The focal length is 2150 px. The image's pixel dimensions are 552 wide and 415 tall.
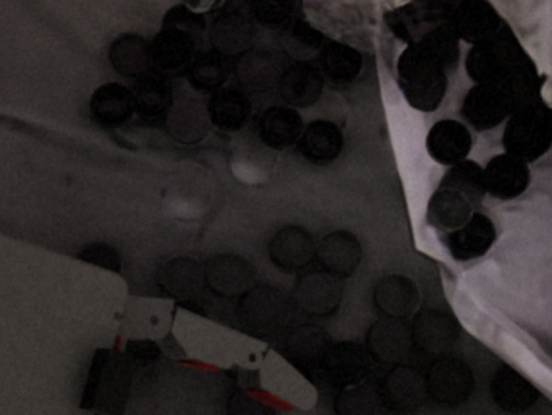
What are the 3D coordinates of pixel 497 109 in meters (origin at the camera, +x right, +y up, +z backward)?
(0.166, 0.073, -1.609)

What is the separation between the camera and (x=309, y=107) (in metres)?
1.615

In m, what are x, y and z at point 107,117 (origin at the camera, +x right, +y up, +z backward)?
(-0.125, 0.067, -1.601)

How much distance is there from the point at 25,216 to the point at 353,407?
11.08 inches

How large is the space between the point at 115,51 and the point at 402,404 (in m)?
0.341

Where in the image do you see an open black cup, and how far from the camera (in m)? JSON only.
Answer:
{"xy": [329, 141], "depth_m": 1.607}

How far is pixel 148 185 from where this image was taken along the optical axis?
5.244 ft

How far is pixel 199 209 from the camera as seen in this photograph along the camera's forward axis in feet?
5.230

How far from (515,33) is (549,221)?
14.1 cm

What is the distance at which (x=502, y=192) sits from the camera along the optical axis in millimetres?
1589

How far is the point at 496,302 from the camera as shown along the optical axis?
1.575 m

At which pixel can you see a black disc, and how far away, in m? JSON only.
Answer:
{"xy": [180, 52], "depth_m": 1.610}

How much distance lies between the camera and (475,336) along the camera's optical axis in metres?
1.546

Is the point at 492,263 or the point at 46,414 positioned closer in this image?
the point at 46,414

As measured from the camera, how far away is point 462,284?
5.109 ft

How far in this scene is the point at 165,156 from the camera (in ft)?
5.263

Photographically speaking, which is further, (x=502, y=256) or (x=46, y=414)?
(x=502, y=256)

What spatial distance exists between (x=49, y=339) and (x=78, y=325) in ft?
0.073

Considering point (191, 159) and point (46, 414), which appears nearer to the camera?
point (46, 414)
